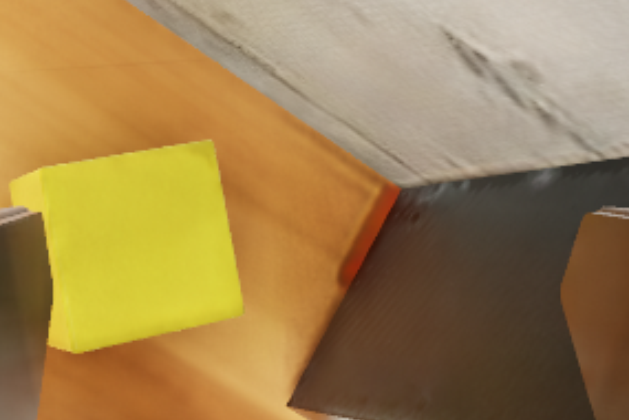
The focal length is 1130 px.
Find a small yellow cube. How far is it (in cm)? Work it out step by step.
Location: (146, 226)
Opposite edges: (110, 157), (143, 337)
Size in pixels = sqrt((143 - 110)^2 + (337 - 157)^2) = 183 px
True size: about 2.9 cm
Distance from the camera = focal length * true size / size in pixels = 1130 * 2.9 / 183 = 17.9 cm
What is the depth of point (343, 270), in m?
0.225
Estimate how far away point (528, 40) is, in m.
0.151
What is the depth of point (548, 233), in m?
0.174
